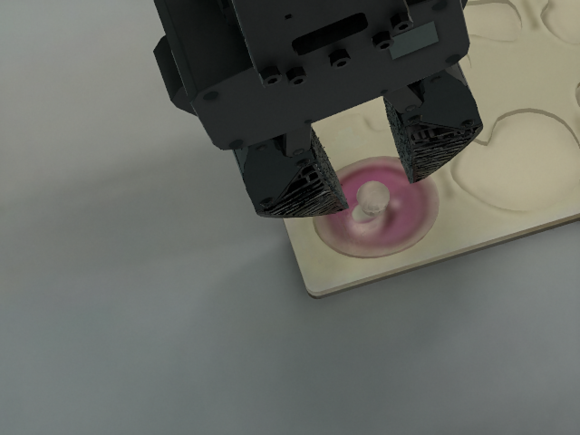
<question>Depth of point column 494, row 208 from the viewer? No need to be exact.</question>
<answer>29 inches</answer>
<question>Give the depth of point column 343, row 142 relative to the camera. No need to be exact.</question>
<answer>30 inches</answer>
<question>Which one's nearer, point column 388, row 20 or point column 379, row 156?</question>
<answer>point column 388, row 20</answer>
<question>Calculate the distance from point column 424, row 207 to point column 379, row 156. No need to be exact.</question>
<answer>1 inch</answer>
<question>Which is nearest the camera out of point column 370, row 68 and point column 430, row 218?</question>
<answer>point column 370, row 68</answer>
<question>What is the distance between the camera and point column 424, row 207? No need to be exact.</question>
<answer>29 inches</answer>
